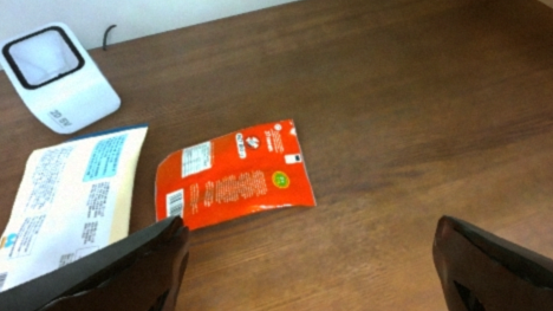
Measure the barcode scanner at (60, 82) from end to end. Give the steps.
True size ≈ 13.9 cm
Opposite edges: (26, 32), (88, 124)
Apparent size = √((88 - 26)² + (124 - 32)²) = 111 px
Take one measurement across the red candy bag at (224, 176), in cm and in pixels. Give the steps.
True size ≈ 15.8 cm
Opposite edges: (155, 191), (303, 161)
Apparent size = √((303 - 155)² + (191 - 161)²) = 151 px
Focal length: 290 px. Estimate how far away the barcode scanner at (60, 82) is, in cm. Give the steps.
Depth = focal length · true size / apparent size = 290 · 13.9 / 111 = 36.3 cm
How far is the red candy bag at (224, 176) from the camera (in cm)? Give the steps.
Depth = focal length · true size / apparent size = 290 · 15.8 / 151 = 30.3 cm
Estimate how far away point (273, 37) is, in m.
0.491
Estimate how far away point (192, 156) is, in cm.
32.0
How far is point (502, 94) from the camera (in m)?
0.374
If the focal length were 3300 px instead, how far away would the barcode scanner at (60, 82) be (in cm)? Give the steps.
Depth = focal length · true size / apparent size = 3300 · 13.9 / 111 = 413.2 cm
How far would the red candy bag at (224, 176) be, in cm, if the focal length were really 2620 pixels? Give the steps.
Depth = focal length · true size / apparent size = 2620 · 15.8 / 151 = 274.1 cm
